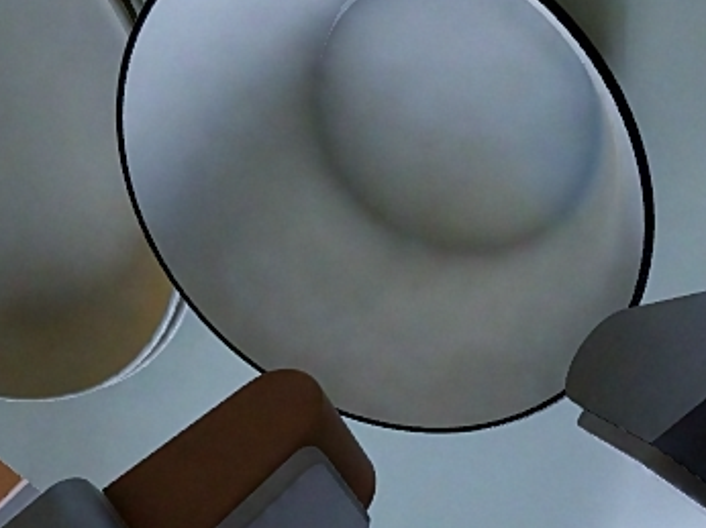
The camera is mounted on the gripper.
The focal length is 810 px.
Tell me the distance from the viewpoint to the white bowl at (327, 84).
20.8 cm
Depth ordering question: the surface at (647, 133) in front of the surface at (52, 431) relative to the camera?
Yes
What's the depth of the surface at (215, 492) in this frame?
11.4 cm
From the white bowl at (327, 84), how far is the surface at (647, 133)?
8.1 cm
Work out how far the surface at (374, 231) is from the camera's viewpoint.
21.9 cm
